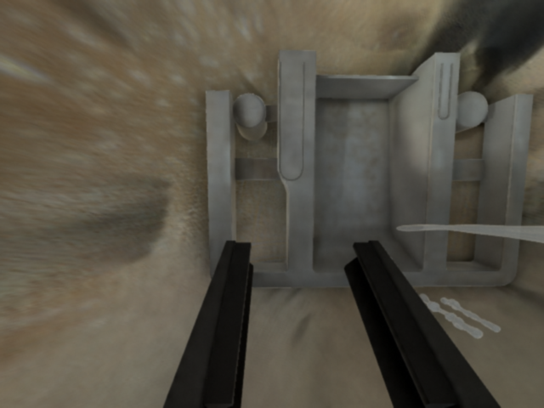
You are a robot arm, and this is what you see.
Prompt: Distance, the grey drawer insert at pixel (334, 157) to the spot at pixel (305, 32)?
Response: My estimate is 4.1 in.

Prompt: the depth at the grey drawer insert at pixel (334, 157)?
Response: I'd say 6.3 in.

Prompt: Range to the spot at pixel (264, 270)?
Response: Estimated at 5.1 in.

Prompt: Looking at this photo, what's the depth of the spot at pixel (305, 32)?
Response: The camera is 6.0 in from the spot at pixel (305, 32).

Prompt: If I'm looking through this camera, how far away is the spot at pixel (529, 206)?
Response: The spot at pixel (529, 206) sits about 5.9 in away.

